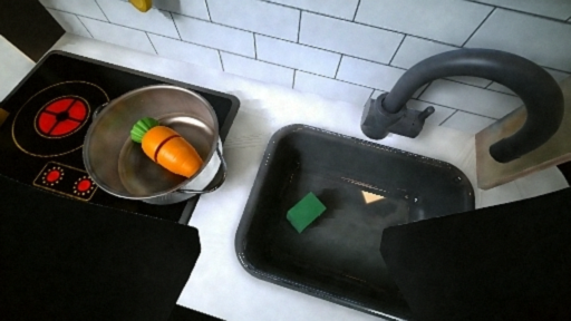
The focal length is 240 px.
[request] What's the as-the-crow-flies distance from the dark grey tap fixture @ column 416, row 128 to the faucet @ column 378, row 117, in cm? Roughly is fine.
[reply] 4 cm
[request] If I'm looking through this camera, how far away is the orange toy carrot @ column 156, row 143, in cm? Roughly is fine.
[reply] 24 cm
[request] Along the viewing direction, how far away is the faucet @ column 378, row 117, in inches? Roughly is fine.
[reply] 10 in
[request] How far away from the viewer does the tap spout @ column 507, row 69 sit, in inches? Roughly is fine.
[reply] 7 in
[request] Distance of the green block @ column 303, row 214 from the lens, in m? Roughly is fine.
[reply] 0.28 m
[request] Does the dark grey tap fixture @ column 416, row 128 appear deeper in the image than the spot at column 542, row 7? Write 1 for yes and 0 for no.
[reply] 1
